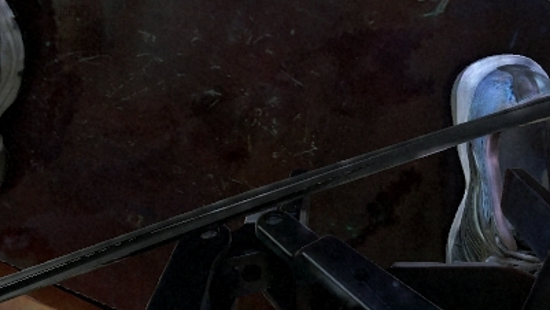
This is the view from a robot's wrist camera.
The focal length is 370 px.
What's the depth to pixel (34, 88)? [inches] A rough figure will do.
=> 16
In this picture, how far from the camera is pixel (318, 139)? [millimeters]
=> 355
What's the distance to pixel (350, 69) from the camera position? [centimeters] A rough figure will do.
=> 33
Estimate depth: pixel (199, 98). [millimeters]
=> 375
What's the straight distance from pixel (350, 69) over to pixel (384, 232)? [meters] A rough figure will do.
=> 0.17
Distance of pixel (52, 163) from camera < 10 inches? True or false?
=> false
